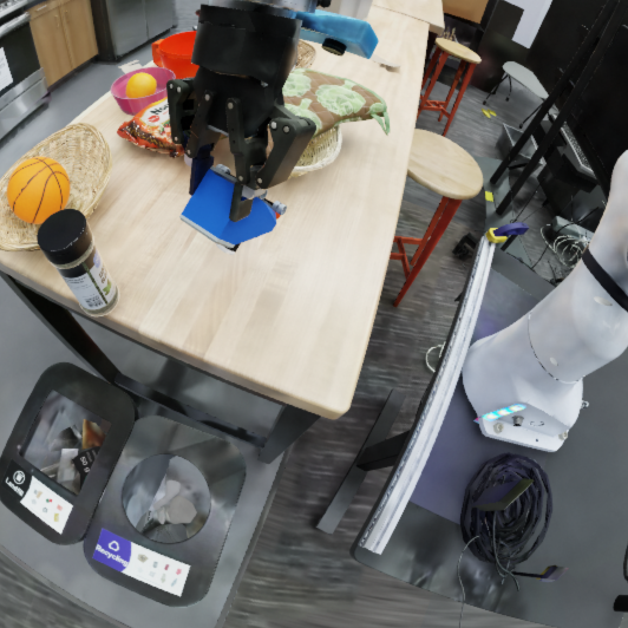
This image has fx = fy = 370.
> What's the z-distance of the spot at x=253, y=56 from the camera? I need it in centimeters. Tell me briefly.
Looks like 19.4 cm.
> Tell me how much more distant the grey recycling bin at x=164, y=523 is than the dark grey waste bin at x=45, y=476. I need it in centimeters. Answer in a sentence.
It's 27.8 cm deeper.
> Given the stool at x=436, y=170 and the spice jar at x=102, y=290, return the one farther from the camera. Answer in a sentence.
It would be the stool.
